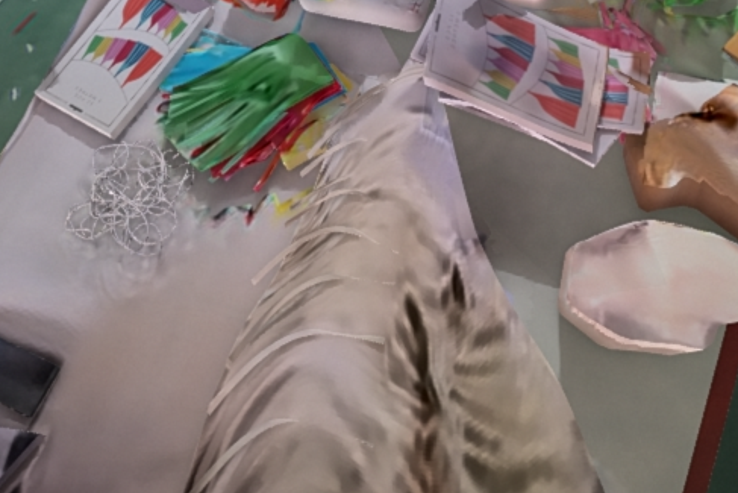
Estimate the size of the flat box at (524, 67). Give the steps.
Real span ≈ 25.5 cm
Edge pixels: (430, 27), (601, 100)
Span in the image = √((601 - 430)² + (100 - 27)²) = 186 px
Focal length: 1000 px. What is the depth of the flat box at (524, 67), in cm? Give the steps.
Depth = focal length × real span / span in the image = 1000 × 25.5 / 186 = 137.1 cm
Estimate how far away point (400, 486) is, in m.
1.178
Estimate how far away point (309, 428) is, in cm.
119.9
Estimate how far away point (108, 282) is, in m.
1.406
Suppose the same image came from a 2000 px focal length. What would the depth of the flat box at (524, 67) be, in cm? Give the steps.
Depth = focal length × real span / span in the image = 2000 × 25.5 / 186 = 274.2 cm
